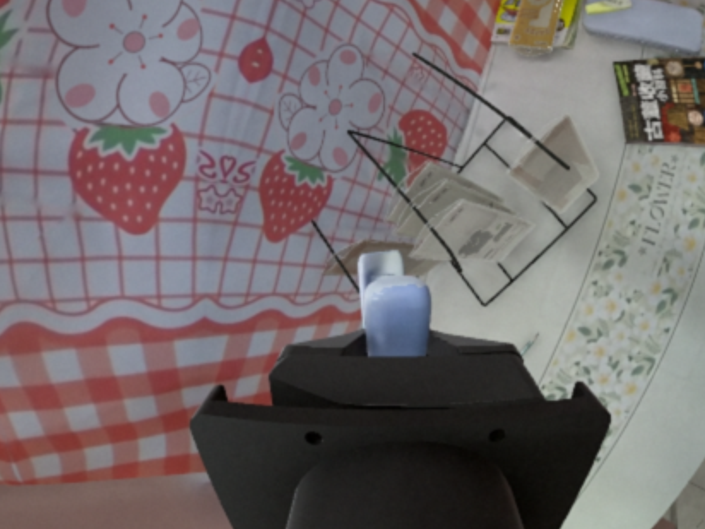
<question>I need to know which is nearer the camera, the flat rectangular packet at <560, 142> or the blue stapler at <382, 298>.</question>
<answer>I'd say the blue stapler.</answer>
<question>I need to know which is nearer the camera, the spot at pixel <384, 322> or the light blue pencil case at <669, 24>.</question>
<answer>I'd say the spot at pixel <384, 322>.</answer>
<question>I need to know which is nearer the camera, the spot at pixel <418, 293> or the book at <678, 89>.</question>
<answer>I'd say the spot at pixel <418, 293>.</answer>
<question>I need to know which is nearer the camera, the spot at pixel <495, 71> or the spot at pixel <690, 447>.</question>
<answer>I'd say the spot at pixel <690, 447>.</answer>
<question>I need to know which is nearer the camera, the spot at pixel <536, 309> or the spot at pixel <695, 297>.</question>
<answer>I'd say the spot at pixel <695, 297>.</answer>
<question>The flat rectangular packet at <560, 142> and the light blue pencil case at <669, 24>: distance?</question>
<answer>They're about 38 centimeters apart.</answer>
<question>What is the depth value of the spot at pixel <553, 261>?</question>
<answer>49 centimeters or so.</answer>
